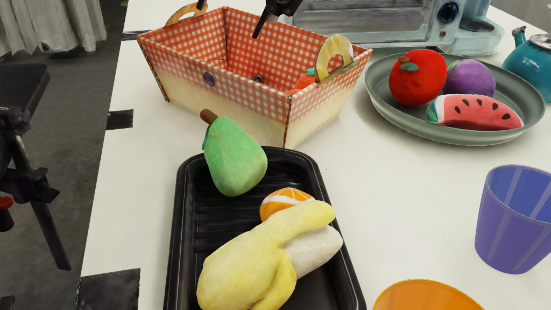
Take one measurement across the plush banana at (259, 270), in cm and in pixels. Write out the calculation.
Physical span ≈ 12.3 cm
Edges: (200, 308), (331, 226)
Span in pixels = √((331 − 200)² + (308 − 226)²) = 155 px
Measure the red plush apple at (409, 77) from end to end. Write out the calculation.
Physical span ≈ 7.7 cm
Edges: (389, 77), (446, 77)
Span in pixels = 446 − 389 = 57 px
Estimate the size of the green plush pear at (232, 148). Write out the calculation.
Physical span ≈ 8.2 cm
Edges: (221, 116), (247, 191)
Span in pixels = √((247 − 221)² + (191 − 116)²) = 79 px
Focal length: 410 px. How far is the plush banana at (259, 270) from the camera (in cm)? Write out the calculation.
Distance = focal length × physical span ÷ span in pixels = 410 × 12.3 ÷ 155 = 32.5 cm
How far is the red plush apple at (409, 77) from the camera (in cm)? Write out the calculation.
Distance = focal length × physical span ÷ span in pixels = 410 × 7.7 ÷ 57 = 55.4 cm
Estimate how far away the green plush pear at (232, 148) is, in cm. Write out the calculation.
Distance = focal length × physical span ÷ span in pixels = 410 × 8.2 ÷ 79 = 42.6 cm
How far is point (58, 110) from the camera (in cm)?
208.1
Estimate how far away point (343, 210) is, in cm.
44.3
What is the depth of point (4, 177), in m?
0.484
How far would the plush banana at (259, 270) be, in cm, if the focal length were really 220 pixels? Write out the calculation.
Distance = focal length × physical span ÷ span in pixels = 220 × 12.3 ÷ 155 = 17.5 cm
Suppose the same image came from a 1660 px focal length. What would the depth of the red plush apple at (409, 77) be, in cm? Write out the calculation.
Distance = focal length × physical span ÷ span in pixels = 1660 × 7.7 ÷ 57 = 224.2 cm
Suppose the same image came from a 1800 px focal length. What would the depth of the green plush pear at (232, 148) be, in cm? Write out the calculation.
Distance = focal length × physical span ÷ span in pixels = 1800 × 8.2 ÷ 79 = 186.8 cm
